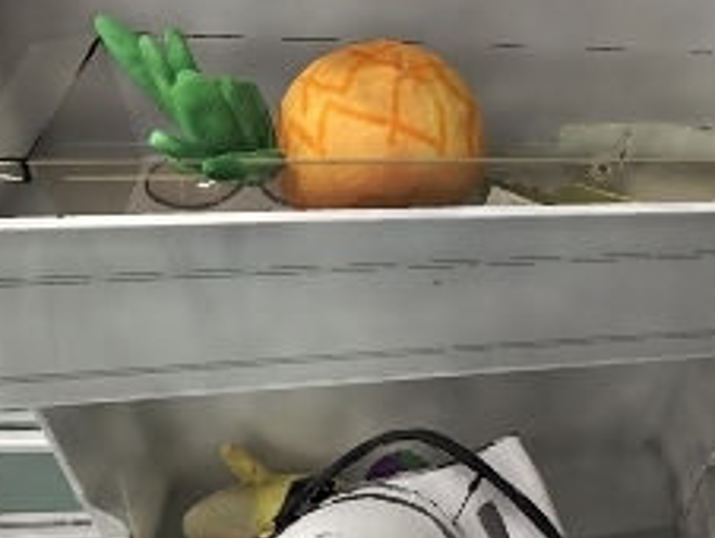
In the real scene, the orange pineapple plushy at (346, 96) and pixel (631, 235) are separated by 120 millimeters, point to point.
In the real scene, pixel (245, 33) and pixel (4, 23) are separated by 104 millimeters, point to point.
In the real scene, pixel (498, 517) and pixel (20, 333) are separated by 202 millimeters, point to point.
